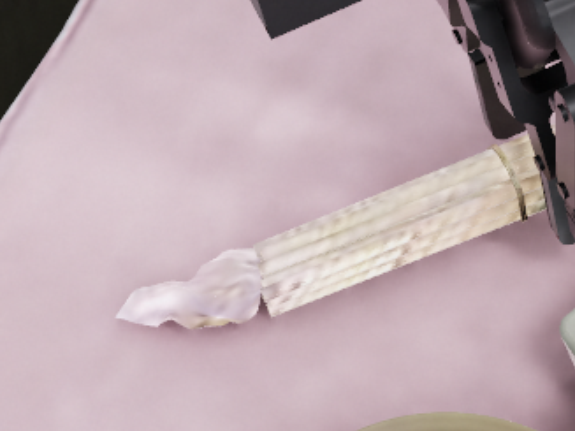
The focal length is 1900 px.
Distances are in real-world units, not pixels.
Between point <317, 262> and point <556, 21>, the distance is 128 mm.
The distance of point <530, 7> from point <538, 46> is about 13 mm.
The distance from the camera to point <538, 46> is 511 mm.
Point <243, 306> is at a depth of 597 mm.
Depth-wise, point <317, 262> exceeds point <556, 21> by 90 mm.
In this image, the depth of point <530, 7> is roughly 503 mm.
